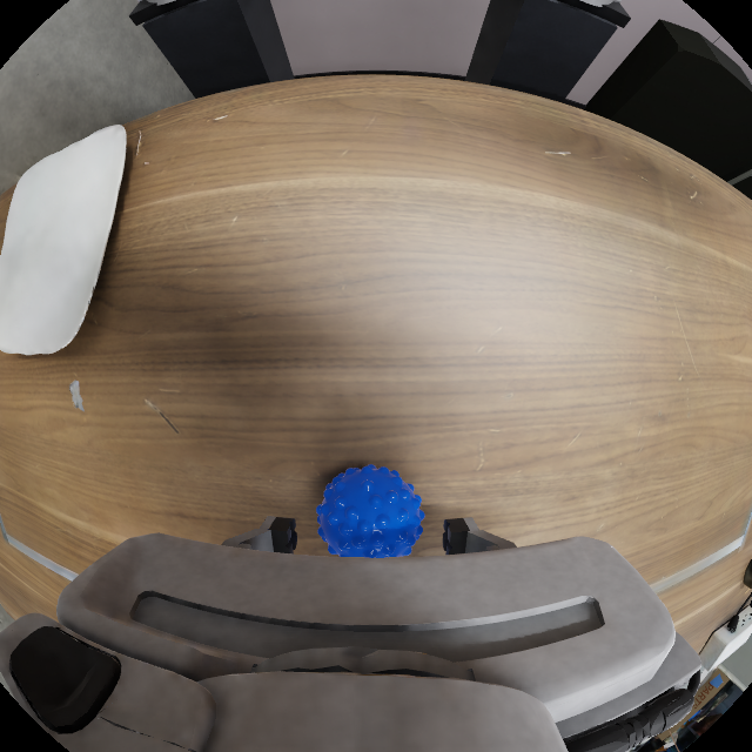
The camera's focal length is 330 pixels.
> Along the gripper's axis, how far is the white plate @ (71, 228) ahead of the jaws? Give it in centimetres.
Approximately 4.4 cm.
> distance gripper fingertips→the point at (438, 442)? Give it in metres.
I'd put it at 0.073 m.
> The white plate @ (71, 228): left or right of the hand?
From what I can see, left.
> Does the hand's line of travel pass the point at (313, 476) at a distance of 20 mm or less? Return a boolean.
False
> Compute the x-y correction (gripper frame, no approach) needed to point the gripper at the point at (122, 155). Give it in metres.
Shift 0.204 m left and 0.260 m up.
